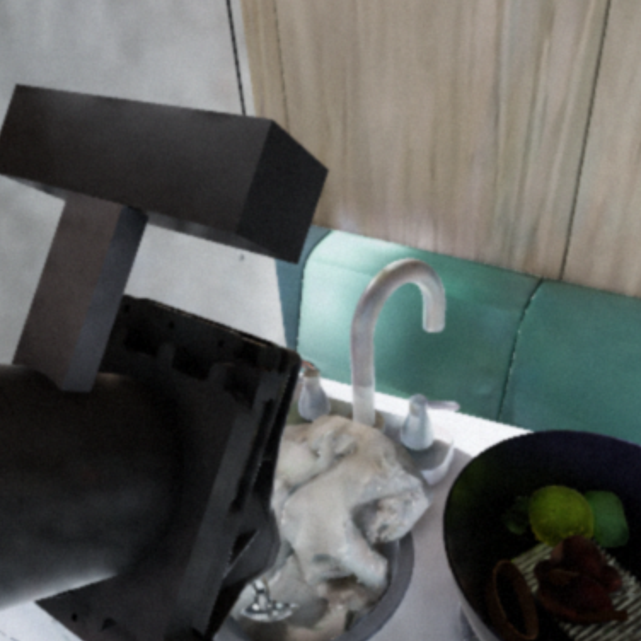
At what distance from the camera does the surface at column 24, row 473 appear (mm)? Just the number. 114
Tell me the distance from the camera to the round yellow-green toy at pixel column 566, row 505. (in mm) Just the number. 324
How far is the surface at column 483, row 79 from where the picture was taken (mm)? Just the number. 1438
I'm trying to figure out if the surface at column 452, row 82 or the brown band at pixel column 491, row 600 is closer to the camera. Which? brown band at pixel column 491, row 600
Along the viewing direction, how far away is the dark red toy at pixel column 577, row 589 (mm)? Just the number. 275
